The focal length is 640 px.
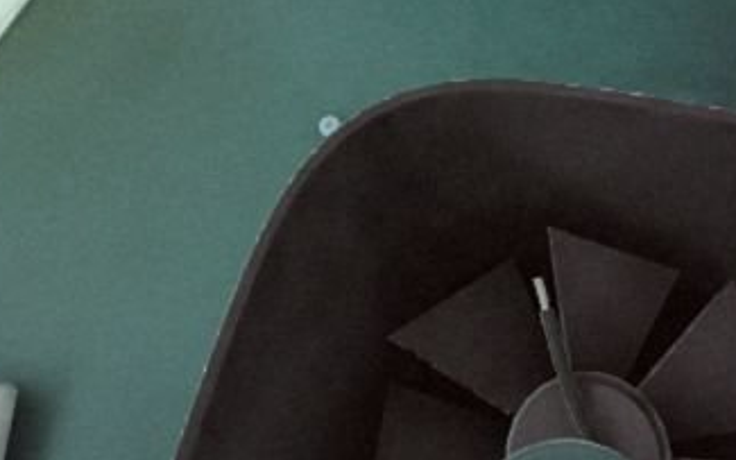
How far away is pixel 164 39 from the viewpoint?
0.28 m

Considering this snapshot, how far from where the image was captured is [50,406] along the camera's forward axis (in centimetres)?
24.9

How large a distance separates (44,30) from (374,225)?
0.20m

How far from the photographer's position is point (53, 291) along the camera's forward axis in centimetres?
26.1

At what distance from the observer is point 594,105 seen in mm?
124

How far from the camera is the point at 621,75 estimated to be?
22.3 centimetres

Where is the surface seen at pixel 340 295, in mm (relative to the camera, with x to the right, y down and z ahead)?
(-4, 15, 166)

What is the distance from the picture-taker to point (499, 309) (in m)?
0.17

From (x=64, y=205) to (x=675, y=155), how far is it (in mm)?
221

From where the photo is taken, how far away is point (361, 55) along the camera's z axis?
0.26m

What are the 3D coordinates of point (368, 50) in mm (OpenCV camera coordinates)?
(3, -71, 255)

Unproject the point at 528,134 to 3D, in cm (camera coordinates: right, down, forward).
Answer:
(3.8, -2.2, 14.4)

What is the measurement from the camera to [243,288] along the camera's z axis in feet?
0.43

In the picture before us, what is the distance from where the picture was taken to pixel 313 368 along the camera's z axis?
162 millimetres
